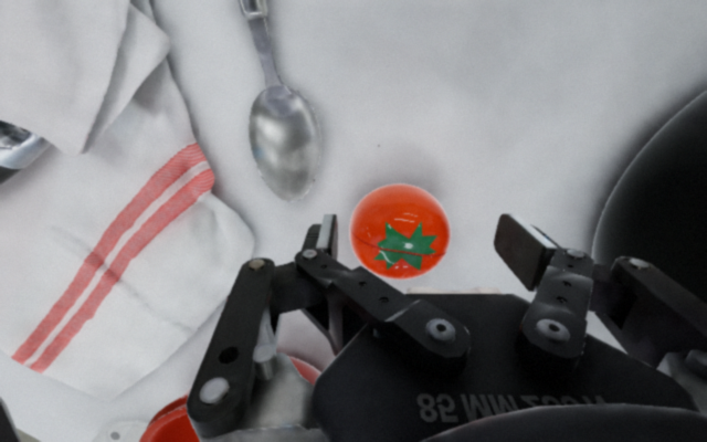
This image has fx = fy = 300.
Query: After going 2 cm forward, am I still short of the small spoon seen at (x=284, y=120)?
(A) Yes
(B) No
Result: A
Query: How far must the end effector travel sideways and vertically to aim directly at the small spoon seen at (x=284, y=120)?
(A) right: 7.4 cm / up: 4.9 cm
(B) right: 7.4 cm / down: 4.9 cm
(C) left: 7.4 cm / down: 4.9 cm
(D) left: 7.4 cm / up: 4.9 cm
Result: D
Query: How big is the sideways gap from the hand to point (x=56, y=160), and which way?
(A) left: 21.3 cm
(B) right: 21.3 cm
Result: A
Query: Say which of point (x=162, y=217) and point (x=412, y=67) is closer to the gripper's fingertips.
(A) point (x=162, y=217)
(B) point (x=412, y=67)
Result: B
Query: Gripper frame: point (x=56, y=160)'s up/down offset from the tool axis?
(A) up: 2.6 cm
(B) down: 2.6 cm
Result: A
